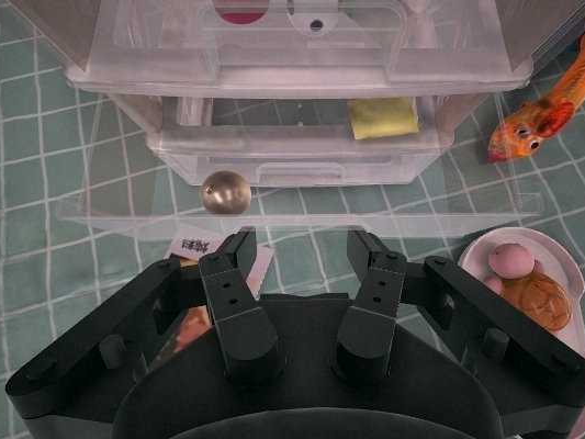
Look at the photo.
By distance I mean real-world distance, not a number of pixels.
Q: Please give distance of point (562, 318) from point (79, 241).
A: 0.401 metres.
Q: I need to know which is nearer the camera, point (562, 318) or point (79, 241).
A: Point (562, 318).
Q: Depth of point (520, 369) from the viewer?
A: 0.063 metres.
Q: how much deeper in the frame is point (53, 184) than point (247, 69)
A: 0.135 metres.
